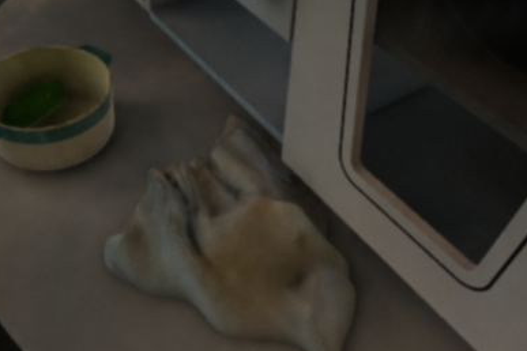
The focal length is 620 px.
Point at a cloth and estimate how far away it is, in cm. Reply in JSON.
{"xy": [273, 245], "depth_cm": 46.9}
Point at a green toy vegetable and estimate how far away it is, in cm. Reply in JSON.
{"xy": [33, 106], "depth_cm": 59.8}
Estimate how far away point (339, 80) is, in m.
0.400
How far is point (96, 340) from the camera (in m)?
0.462
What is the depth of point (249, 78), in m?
0.565
